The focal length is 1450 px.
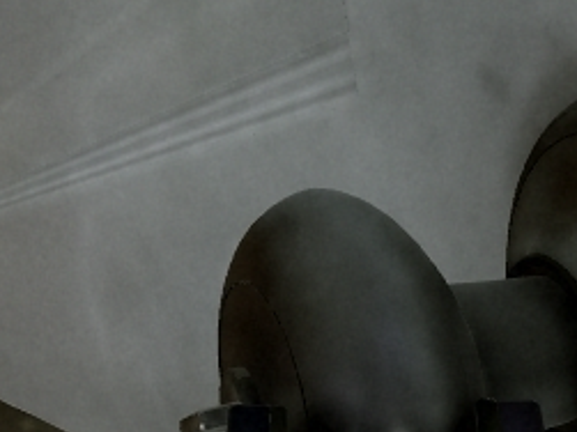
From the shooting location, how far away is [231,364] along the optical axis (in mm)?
189

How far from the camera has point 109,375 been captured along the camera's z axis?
557 mm

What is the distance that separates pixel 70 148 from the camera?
2.007ft

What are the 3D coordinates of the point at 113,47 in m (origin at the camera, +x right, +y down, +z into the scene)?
(-0.058, -0.056, 0.489)

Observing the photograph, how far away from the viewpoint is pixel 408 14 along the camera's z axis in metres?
0.265

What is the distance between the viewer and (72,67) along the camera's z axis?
1.803 ft

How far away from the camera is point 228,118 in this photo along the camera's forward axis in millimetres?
383

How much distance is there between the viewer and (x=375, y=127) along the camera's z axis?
0.286 m

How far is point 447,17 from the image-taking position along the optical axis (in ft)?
0.824

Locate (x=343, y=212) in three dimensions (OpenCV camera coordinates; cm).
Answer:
(0.7, 0.0, 17.6)

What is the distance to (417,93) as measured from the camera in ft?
0.875
